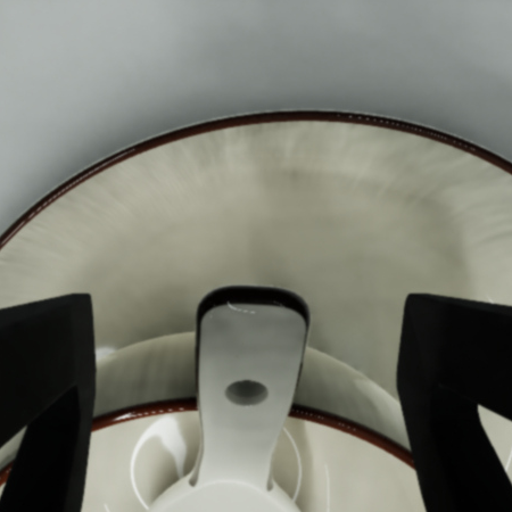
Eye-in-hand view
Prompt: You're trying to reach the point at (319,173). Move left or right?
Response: right

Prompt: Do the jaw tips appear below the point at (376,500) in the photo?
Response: no

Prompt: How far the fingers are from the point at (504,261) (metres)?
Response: 0.10

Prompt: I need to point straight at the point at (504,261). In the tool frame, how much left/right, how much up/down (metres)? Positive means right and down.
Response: (0.07, 0.02)

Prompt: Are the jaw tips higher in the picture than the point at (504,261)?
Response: no

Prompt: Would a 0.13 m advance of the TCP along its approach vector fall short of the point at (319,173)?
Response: no

